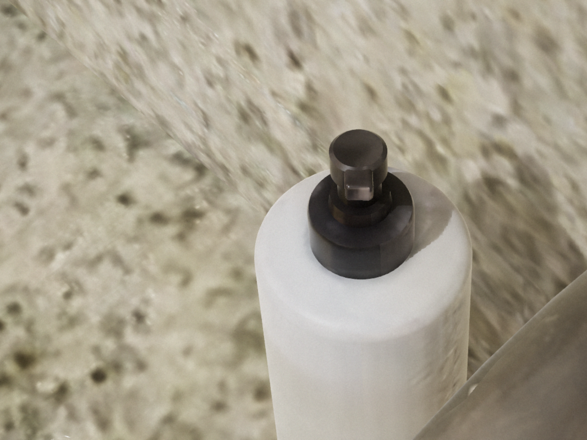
depth at pixel [522, 405] (metres): 0.203
pixel [332, 362] or pixel [15, 395] nearer camera: pixel [332, 362]
direct distance pixel [522, 405]–pixel [38, 102] (metres): 0.542
